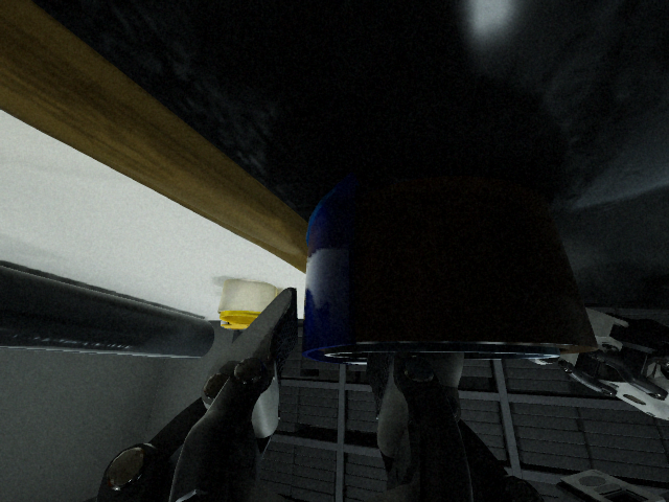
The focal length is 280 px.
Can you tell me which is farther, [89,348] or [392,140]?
[89,348]

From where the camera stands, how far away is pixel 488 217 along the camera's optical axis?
7.4 centimetres

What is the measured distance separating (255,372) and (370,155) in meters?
0.072

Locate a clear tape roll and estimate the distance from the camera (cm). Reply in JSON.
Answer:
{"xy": [240, 300], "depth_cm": 38.5}

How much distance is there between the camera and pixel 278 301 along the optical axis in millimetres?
110

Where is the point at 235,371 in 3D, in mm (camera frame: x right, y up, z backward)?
(-27, -33, -75)

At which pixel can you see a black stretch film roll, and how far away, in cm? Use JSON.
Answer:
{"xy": [133, 323], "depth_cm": 52.2}

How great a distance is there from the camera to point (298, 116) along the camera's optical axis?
0.078 metres

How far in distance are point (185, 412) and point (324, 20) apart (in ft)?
0.337

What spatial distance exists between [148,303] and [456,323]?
2.293 ft

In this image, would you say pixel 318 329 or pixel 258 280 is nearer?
pixel 318 329

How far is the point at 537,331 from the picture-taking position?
64 mm

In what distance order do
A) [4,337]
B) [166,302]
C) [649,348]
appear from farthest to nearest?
[166,302]
[4,337]
[649,348]

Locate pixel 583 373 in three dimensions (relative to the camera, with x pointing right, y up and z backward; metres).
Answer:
(0.202, -0.099, -0.224)

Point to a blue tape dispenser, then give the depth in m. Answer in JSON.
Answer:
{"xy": [330, 230], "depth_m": 0.092}

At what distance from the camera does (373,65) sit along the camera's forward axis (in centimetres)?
6.2

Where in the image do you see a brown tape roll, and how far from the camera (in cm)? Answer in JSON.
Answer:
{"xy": [425, 243], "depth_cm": 7.3}

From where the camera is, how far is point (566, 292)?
0.073 meters

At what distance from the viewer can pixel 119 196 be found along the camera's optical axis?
0.683 ft

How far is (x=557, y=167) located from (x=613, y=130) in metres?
0.015

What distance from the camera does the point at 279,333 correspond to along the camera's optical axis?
9.8 cm
